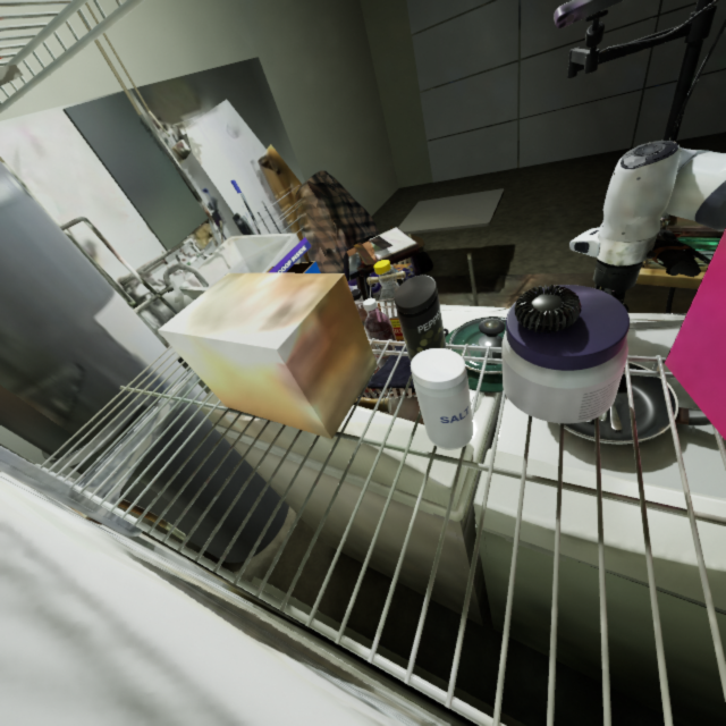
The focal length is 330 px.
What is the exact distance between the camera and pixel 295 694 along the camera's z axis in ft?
0.445

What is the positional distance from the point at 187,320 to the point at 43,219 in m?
0.853

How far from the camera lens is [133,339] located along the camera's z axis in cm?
100.2

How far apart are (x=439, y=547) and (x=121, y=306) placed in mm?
1134

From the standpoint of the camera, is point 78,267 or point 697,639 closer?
point 697,639

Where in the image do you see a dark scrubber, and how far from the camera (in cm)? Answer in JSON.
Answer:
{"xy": [537, 312], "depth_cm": 25.8}

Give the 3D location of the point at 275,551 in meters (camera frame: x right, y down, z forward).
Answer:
(-0.408, 0.878, 1.544)

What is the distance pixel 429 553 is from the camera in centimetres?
79.4

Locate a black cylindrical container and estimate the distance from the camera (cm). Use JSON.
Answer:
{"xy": [424, 335], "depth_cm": 35.8}

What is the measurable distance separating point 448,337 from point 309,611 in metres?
1.070

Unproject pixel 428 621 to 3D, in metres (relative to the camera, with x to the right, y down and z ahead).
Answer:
(0.235, 0.929, 1.196)

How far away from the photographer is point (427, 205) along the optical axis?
7.835 feet

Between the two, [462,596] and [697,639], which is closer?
[697,639]

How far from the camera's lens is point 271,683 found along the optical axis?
0.132 meters

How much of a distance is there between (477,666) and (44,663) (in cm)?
144.4

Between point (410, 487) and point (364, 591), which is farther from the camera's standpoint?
point (364, 591)

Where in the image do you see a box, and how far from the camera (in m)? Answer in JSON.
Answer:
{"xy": [253, 330], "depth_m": 0.296}

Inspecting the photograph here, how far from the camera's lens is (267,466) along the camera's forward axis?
0.954 m

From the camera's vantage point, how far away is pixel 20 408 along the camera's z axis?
0.841 m

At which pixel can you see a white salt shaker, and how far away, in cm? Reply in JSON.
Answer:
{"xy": [438, 369], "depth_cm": 25.4}

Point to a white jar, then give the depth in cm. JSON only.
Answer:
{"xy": [582, 397], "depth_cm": 26.3}

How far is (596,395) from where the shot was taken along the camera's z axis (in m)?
0.262
